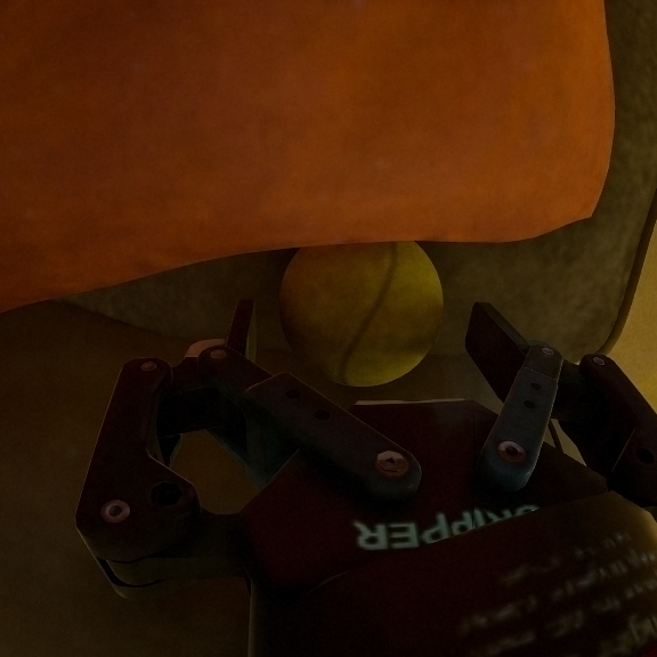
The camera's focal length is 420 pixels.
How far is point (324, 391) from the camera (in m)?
0.19
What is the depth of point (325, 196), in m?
0.07
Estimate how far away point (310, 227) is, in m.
0.08
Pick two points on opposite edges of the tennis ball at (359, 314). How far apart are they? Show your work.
Actual size ≈ 5.9 cm
Edge pixels: (280, 319), (443, 309)
Size in pixels = sqrt((443 - 280)^2 + (319 - 309)^2) = 163 px
